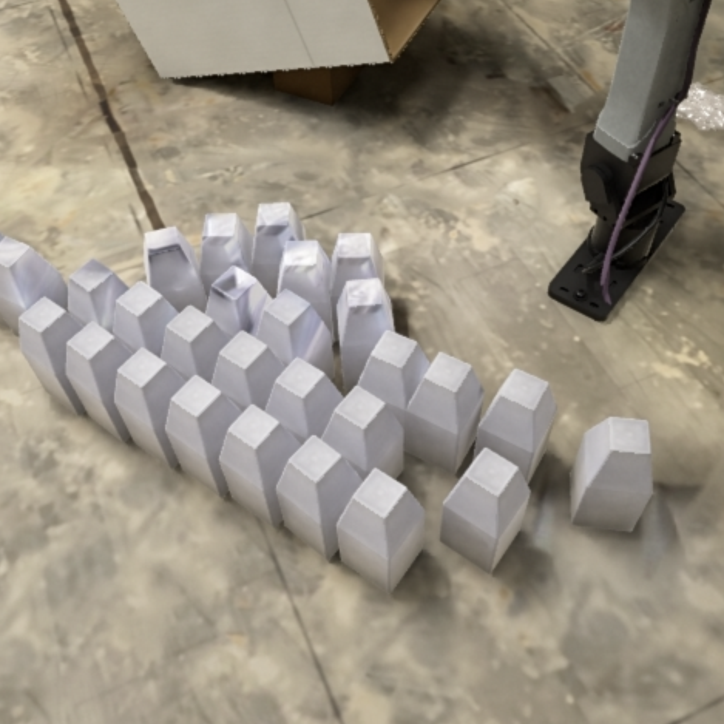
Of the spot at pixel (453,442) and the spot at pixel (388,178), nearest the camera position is the spot at pixel (453,442).
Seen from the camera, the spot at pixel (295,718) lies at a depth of 66 cm.
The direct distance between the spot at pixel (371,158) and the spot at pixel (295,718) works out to 64 cm.
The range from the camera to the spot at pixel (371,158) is 102 cm.
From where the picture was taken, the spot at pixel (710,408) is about 80 cm away.
